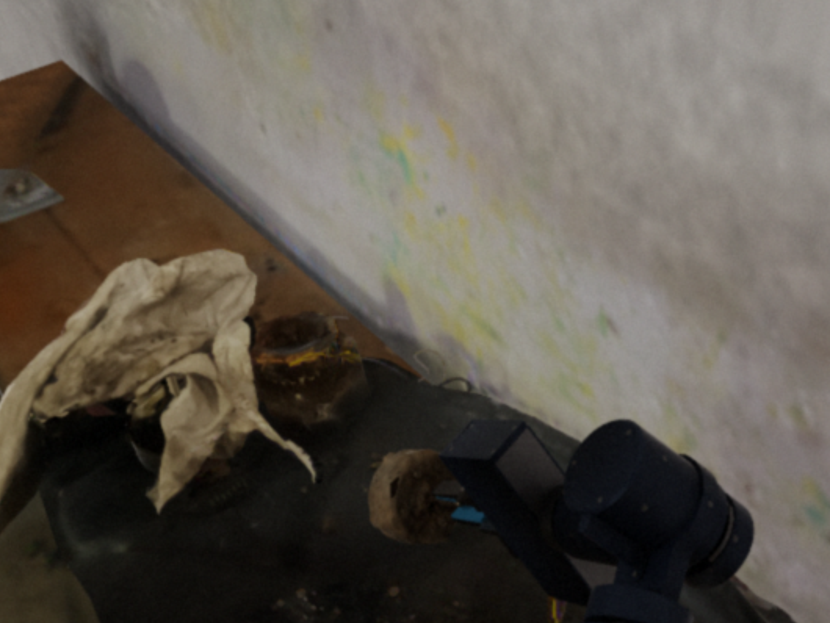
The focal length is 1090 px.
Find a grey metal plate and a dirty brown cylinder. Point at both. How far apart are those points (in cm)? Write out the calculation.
Grey metal plate: at (10, 191), depth ≈ 155.8 cm
Dirty brown cylinder: at (296, 352), depth ≈ 109.9 cm
Difference across the image ≈ 52.2 cm
Depth difference = 155.8 - 109.9 = 45.9 cm
Total distance = √(difference across the image² + depth difference²) = √(52.2² + 45.9²) = 69.5 cm
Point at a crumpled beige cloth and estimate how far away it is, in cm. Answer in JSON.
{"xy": [168, 324], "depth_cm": 113.4}
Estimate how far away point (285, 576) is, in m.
1.01
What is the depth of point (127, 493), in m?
1.10
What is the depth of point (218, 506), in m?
1.08
